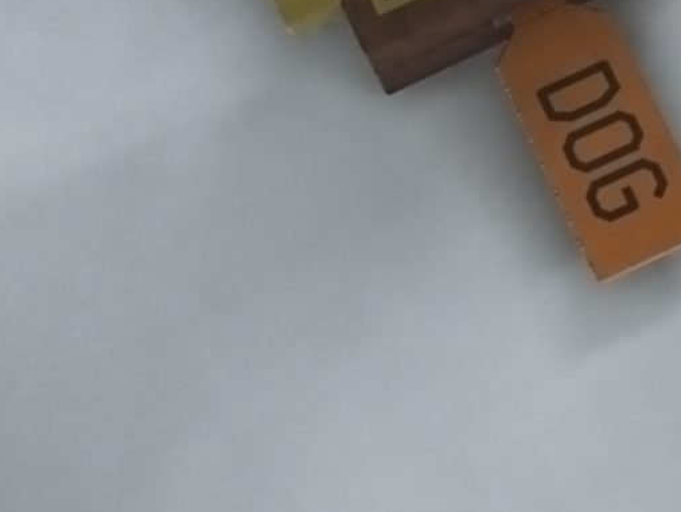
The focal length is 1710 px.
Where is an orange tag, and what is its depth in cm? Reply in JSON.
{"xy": [614, 197], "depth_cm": 29.0}
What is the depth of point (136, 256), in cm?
31.0
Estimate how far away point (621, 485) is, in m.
0.292
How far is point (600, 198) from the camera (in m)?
0.290
